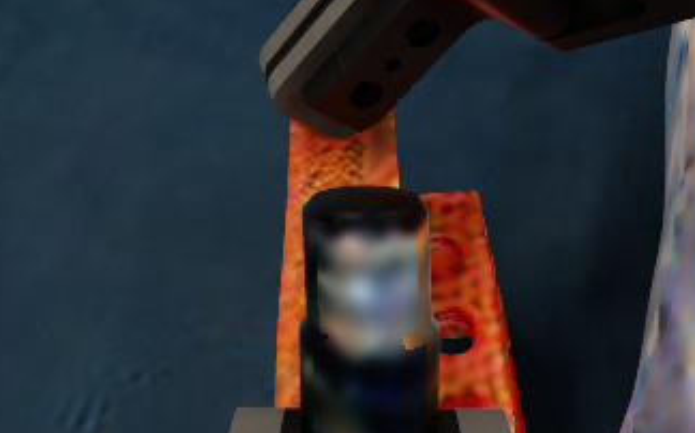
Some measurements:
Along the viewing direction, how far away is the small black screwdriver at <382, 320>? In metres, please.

0.096

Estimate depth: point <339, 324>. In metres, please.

0.097

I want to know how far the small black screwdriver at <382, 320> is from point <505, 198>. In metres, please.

0.221

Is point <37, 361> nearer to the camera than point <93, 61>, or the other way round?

point <37, 361>

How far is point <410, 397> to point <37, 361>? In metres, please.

0.200

